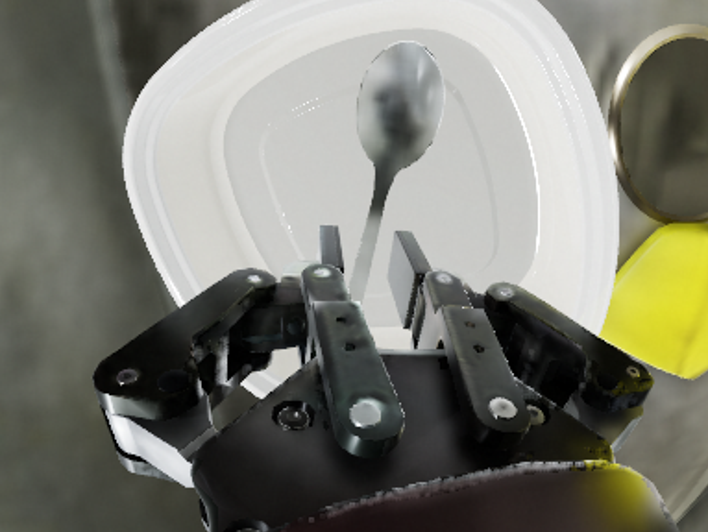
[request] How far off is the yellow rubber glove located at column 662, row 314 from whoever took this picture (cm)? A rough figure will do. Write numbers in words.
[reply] seventeen centimetres
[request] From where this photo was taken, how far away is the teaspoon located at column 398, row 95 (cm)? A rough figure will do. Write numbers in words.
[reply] sixteen centimetres
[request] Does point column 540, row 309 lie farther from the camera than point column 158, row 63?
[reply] no
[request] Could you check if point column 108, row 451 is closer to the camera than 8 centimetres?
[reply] no
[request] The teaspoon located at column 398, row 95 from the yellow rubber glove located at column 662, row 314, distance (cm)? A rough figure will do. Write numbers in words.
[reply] sixteen centimetres
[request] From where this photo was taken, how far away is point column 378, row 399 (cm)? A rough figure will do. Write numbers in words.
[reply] seven centimetres
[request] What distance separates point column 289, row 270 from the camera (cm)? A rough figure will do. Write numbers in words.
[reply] thirteen centimetres
